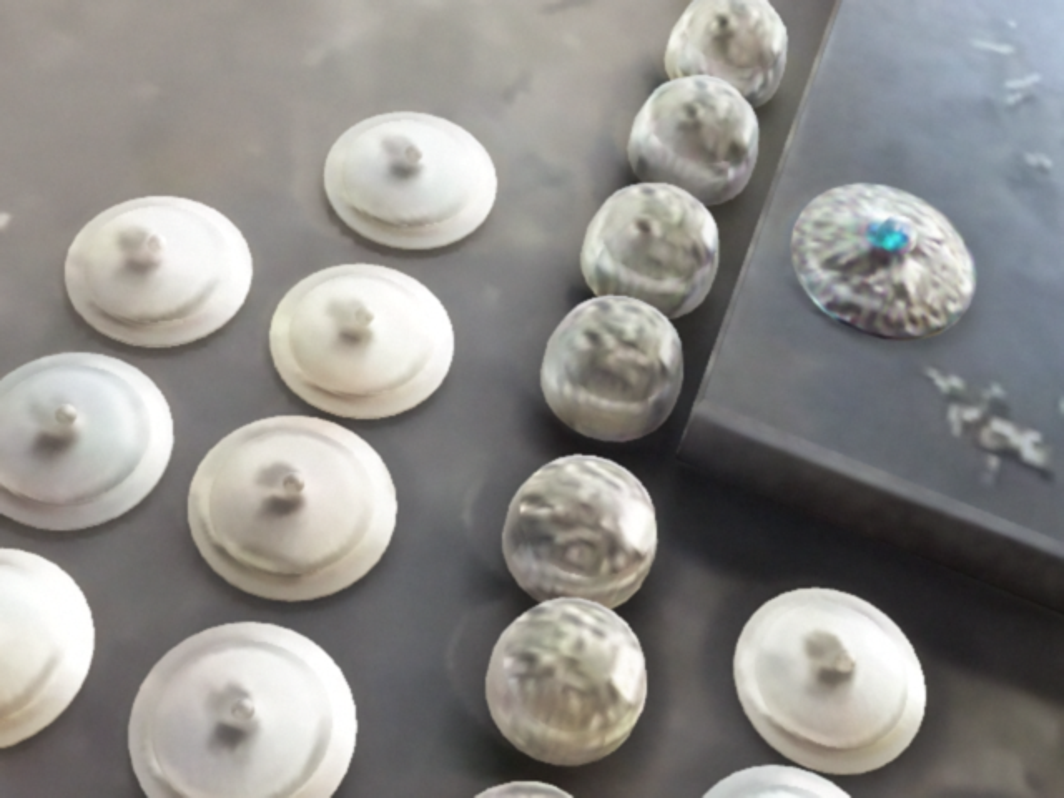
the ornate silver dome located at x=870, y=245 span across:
2.8 cm
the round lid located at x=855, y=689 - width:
2.7 cm
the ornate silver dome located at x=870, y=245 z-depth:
21.9 cm
